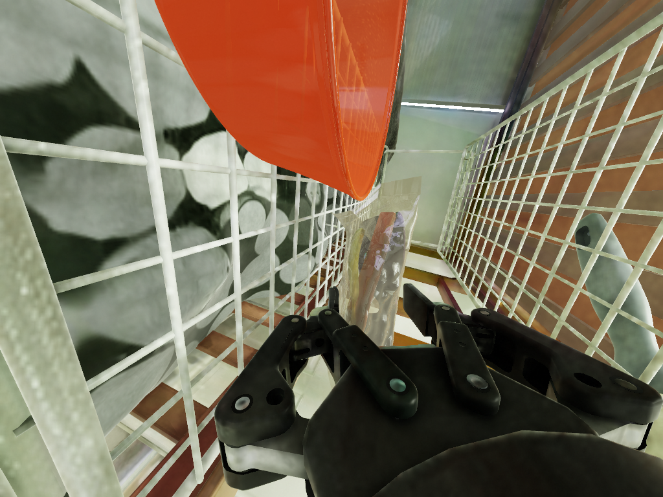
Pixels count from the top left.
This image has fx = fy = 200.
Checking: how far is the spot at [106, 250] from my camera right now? about 155 mm
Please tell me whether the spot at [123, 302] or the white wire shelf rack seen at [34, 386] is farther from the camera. the spot at [123, 302]
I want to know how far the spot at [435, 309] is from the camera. about 116 mm
